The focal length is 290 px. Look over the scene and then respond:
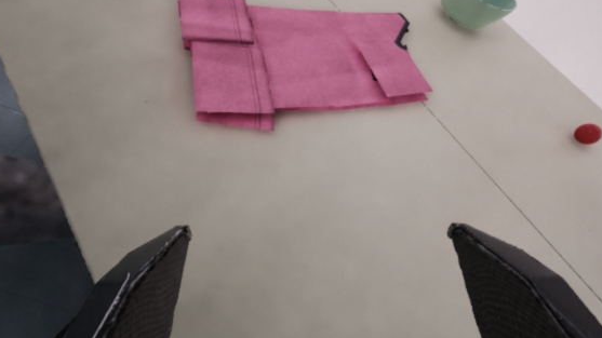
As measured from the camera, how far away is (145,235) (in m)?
0.22

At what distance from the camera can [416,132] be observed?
362 mm

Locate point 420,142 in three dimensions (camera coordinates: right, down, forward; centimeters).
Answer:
(14.7, -3.3, 35.6)

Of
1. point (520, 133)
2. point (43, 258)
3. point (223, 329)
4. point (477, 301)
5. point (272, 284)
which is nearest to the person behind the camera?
point (477, 301)

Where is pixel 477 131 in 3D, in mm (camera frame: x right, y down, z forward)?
(244, -52, 400)

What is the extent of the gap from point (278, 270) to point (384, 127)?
0.21 metres

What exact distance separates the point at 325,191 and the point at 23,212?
342mm

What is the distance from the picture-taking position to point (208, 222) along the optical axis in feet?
0.77

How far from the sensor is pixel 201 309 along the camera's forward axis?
0.669 ft

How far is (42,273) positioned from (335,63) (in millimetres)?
980

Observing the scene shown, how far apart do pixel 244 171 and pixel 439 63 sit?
37.1cm

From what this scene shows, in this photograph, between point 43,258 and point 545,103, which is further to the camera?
point 43,258

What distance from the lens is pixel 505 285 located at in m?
0.07

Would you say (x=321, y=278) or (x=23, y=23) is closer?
(x=321, y=278)

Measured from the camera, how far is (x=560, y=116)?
1.603 ft

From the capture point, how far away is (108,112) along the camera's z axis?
10.06 inches

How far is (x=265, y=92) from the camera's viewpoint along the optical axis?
0.973ft

